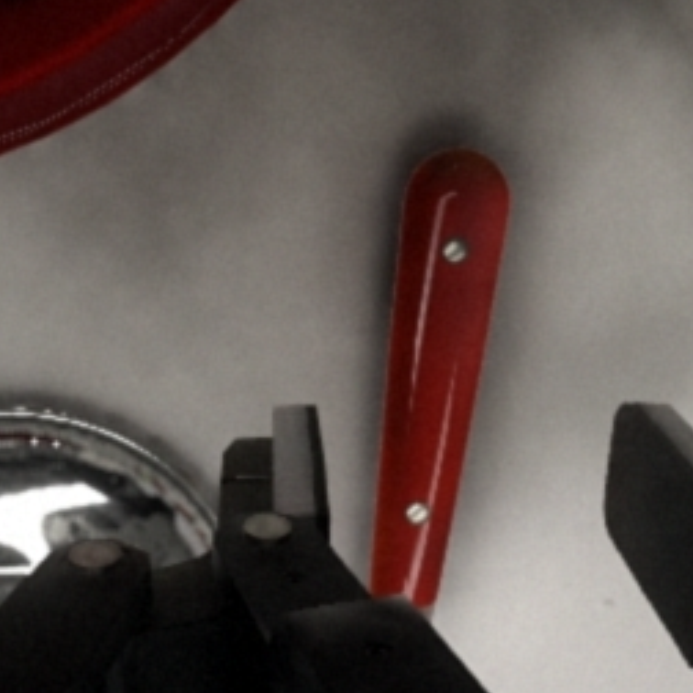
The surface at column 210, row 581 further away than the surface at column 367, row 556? No.
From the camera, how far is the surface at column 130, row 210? Judging by eye, the surface at column 130, row 210 is 201 mm from the camera.
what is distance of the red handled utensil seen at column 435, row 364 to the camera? The distance from the camera to the red handled utensil seen at column 435, row 364 is 203 mm.
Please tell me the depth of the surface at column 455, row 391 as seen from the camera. The camera sees the surface at column 455, row 391 at a depth of 205 mm.
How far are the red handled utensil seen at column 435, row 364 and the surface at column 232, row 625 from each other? The estimated distance from the surface at column 232, row 625 to the red handled utensil seen at column 435, row 364 is 95 mm.
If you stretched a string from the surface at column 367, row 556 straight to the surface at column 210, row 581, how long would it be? The segment joining the surface at column 367, row 556 and the surface at column 210, row 581 has a length of 109 mm.
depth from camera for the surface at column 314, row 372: The surface at column 314, row 372 has a depth from the camera of 214 mm.
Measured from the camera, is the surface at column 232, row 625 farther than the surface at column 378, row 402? No.
